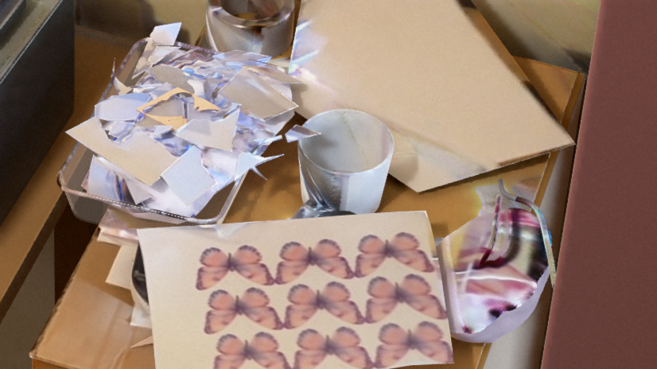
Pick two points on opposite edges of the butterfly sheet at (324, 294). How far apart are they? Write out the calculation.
True size ≈ 21.2 cm
Edges: (149, 307), (442, 287)
Apparent size = √((442 - 149)² + (307 - 287)²) = 294 px
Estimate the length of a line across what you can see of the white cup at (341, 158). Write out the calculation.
True size ≈ 8.0 cm
Edges: (331, 208), (353, 109)
Apparent size = √((353 - 331)² + (208 - 109)²) = 101 px
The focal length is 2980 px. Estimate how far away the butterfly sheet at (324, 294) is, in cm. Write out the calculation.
Distance from the camera = focal length × true size / apparent size = 2980 × 21.2 / 294 = 214.9 cm
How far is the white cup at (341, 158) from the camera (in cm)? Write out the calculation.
Distance from the camera = focal length × true size / apparent size = 2980 × 8.0 / 101 = 236.0 cm
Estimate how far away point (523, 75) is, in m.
2.33
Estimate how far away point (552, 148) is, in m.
2.30
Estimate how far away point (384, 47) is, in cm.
233.9
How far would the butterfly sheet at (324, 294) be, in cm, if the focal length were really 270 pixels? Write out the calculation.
Distance from the camera = focal length × true size / apparent size = 270 × 21.2 / 294 = 19.5 cm
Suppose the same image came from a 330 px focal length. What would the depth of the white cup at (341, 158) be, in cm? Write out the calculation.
Distance from the camera = focal length × true size / apparent size = 330 × 8.0 / 101 = 26.1 cm
